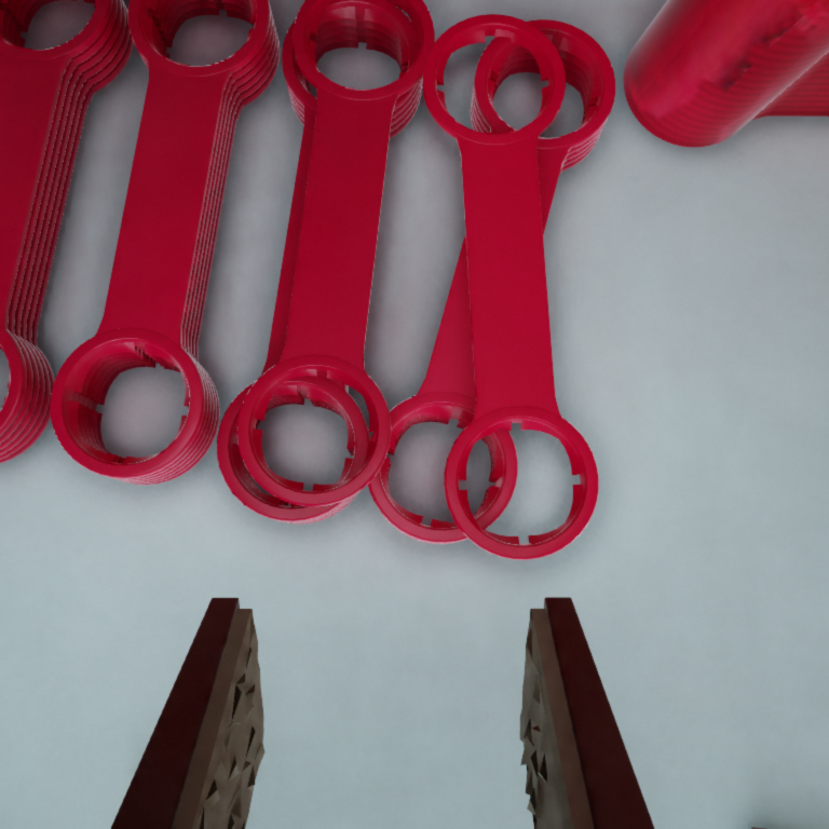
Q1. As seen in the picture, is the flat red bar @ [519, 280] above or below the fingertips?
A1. In the picture, the flat red bar @ [519, 280] is above the fingertips.

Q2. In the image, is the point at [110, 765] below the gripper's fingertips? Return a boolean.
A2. True.

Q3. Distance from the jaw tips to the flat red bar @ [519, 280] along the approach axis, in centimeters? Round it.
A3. Projected onto the approach axis, the distance from the fingertips to the flat red bar @ [519, 280] comes to 13 cm.

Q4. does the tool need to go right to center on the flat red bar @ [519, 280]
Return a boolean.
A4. true

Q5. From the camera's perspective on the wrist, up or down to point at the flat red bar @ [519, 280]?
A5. Seen from the hand camera, aiming at the flat red bar @ [519, 280] calls for a shift up.

